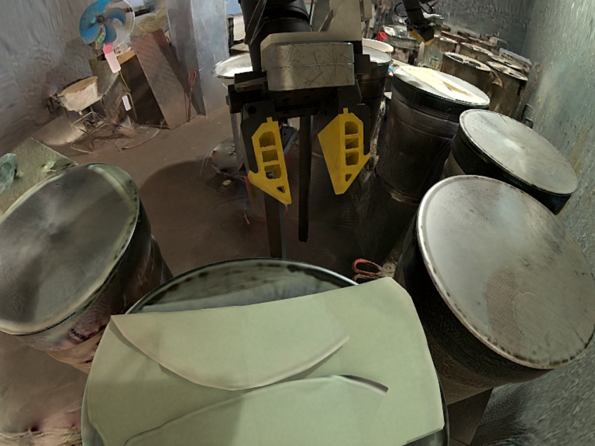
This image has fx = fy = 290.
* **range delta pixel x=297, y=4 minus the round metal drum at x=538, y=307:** -11 centimeters.
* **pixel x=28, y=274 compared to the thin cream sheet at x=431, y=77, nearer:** Pixel x=28, y=274.
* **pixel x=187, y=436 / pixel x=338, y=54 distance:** 32 centimeters.
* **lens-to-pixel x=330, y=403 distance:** 24 centimeters.
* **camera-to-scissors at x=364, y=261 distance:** 89 centimeters.
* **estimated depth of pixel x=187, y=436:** 21 centimeters.
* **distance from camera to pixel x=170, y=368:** 25 centimeters.
